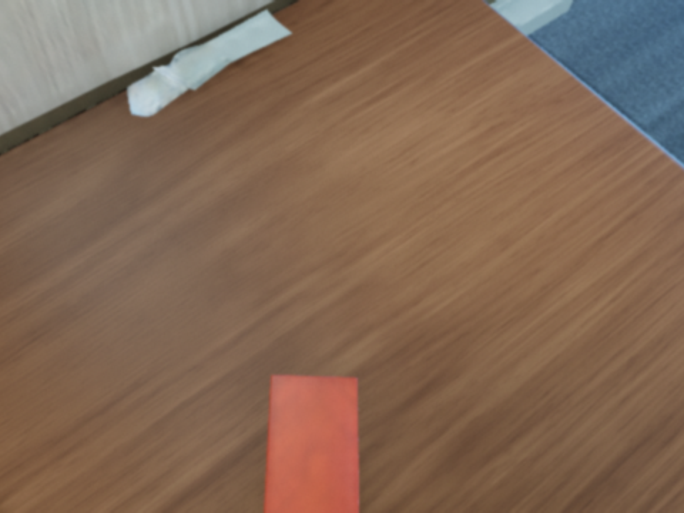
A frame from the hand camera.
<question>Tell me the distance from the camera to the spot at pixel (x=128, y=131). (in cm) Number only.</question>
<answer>36.6</answer>
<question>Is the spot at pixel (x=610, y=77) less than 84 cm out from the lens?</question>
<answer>No</answer>
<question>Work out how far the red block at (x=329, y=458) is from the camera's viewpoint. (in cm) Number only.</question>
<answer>22.9</answer>
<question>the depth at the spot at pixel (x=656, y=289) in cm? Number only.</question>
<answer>34.0</answer>
